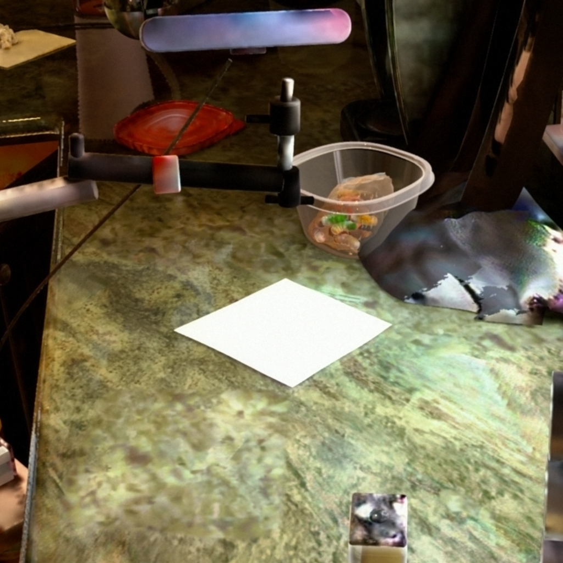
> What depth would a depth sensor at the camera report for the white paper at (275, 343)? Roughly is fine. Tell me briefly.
Estimated at 1.3 m.
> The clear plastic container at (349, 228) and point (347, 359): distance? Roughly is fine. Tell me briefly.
Roughly 0.2 m.
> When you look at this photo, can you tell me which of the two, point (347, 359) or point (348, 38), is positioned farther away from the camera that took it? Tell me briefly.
point (348, 38)
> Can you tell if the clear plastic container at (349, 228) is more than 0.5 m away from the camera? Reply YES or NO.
YES
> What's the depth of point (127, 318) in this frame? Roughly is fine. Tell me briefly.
Depth: 1.3 m.
